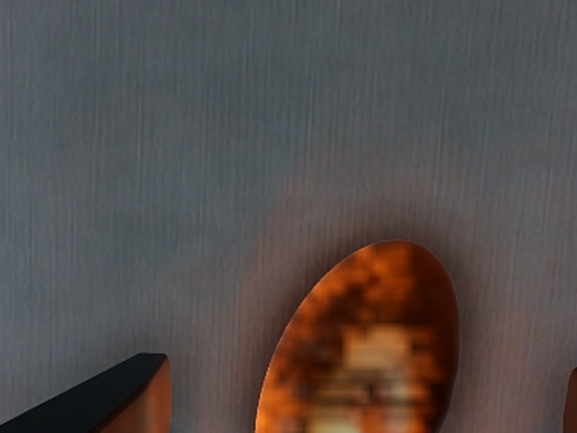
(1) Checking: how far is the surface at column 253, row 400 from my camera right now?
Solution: 5.1 inches
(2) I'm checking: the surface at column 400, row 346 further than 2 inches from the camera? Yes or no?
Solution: yes
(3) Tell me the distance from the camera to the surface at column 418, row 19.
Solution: 4.8 inches
